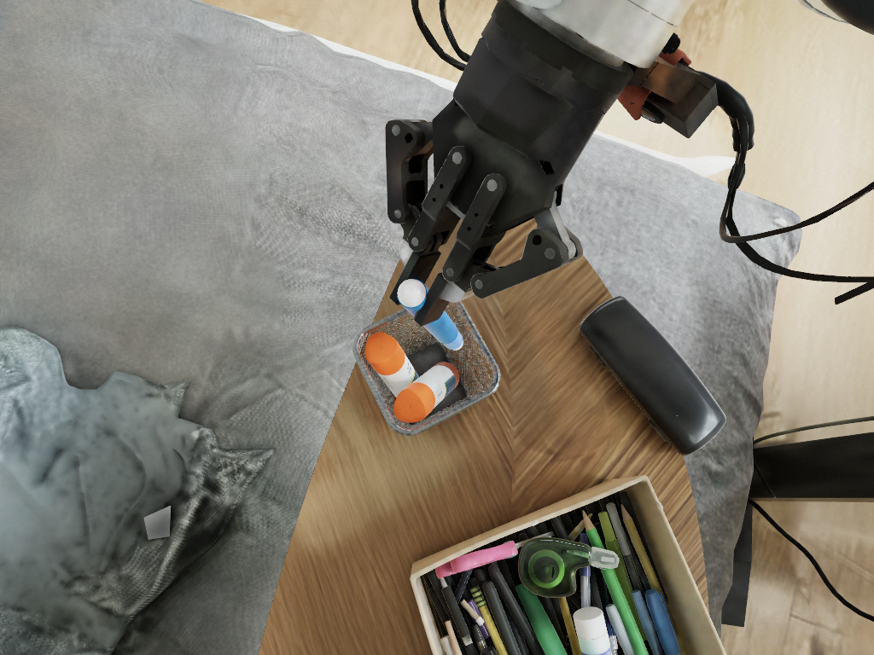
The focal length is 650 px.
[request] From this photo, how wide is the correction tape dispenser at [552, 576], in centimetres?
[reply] 4.6 centimetres
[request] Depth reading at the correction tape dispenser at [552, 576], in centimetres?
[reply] 53.6 centimetres
